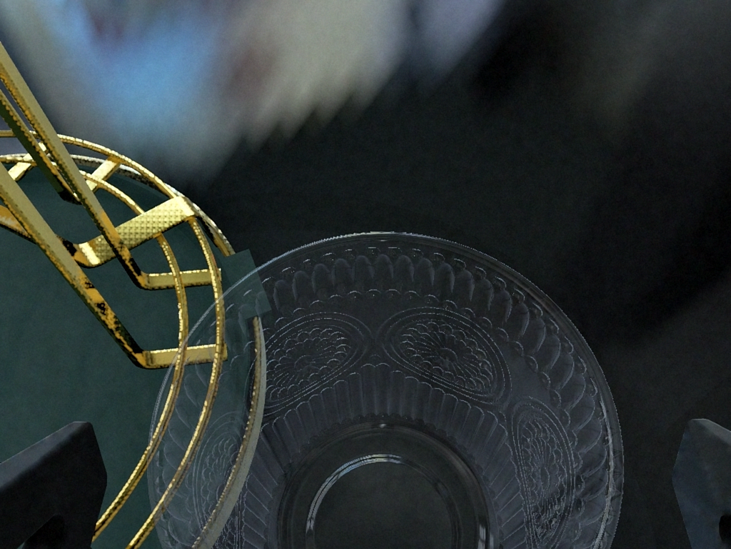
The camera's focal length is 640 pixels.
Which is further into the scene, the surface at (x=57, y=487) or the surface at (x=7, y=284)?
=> The surface at (x=7, y=284).
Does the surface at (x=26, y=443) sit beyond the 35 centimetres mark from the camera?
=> No.
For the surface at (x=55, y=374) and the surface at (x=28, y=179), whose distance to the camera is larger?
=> The surface at (x=28, y=179).
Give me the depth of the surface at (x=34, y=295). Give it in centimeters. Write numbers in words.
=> Twenty-three centimetres.
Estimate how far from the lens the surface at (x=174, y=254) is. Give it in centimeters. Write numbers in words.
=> Twenty-four centimetres.
